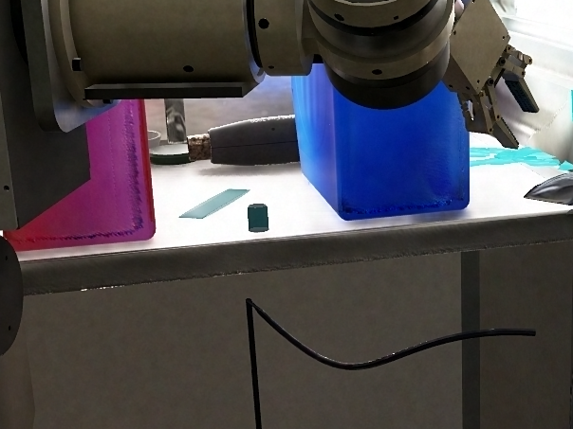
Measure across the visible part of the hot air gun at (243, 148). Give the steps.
Actual size ≈ 6.3 cm
Edges: (241, 121), (245, 165)
Size in pixels = √((245 - 241)² + (165 - 121)²) = 44 px
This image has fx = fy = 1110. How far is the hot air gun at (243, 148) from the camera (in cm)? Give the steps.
Distance from the camera = focal length × actual size / size in pixels = 1110 × 6.3 / 44 = 158.9 cm
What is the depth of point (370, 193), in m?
1.28
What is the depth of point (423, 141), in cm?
128.2
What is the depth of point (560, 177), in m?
1.41
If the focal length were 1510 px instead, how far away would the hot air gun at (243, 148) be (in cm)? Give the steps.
Distance from the camera = focal length × actual size / size in pixels = 1510 × 6.3 / 44 = 216.2 cm
